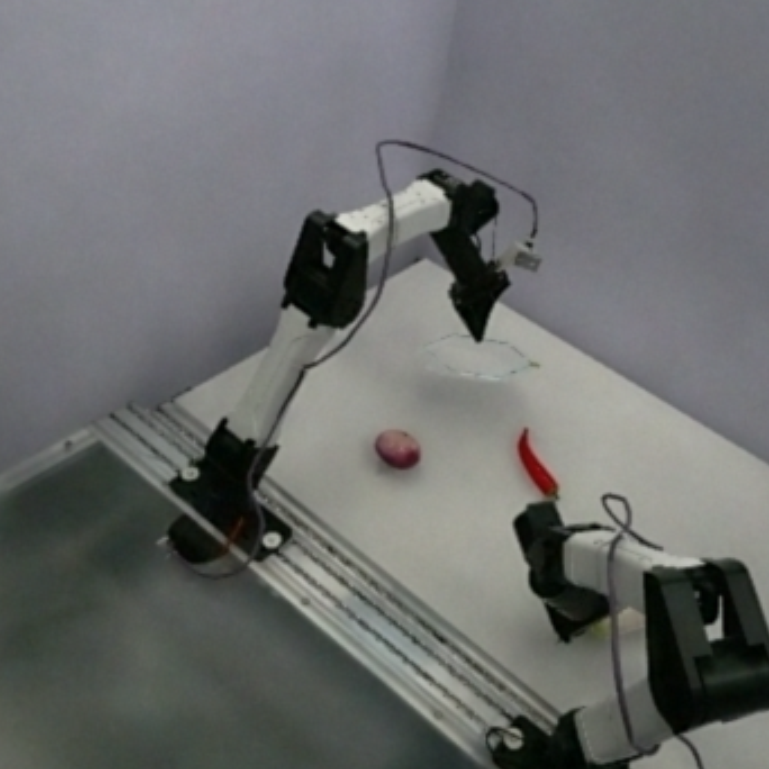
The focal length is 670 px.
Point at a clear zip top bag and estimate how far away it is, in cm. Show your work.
Location: (464, 354)
Edges: (418, 349), (536, 368)
Span in pixels = √((536 - 418)² + (368 - 349)²) = 120 px
Physical span ≈ 22.5 cm
Depth = focal length × physical span / span in pixels = 670 × 22.5 / 120 = 125.6 cm
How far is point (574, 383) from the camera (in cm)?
140.4
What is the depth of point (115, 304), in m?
1.005
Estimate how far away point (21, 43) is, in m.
0.721
